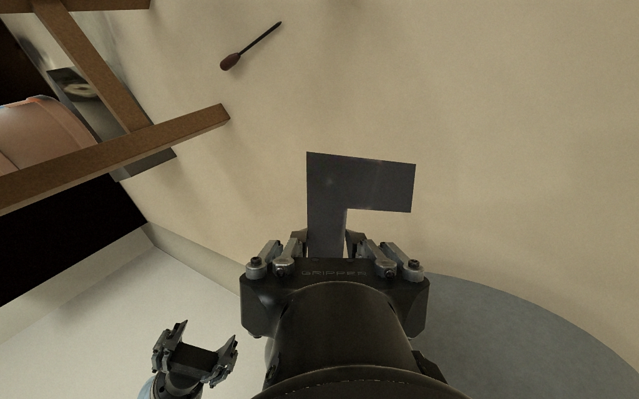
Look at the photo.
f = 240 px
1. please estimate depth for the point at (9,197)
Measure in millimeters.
299 millimeters
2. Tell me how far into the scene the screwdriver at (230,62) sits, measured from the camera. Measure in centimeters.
40.8 centimeters
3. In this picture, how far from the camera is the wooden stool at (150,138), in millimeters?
409 millimeters
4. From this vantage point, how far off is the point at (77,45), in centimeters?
37.6 centimeters
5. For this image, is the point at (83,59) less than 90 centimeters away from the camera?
Yes
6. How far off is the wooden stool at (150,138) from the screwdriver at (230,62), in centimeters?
18.6 centimeters
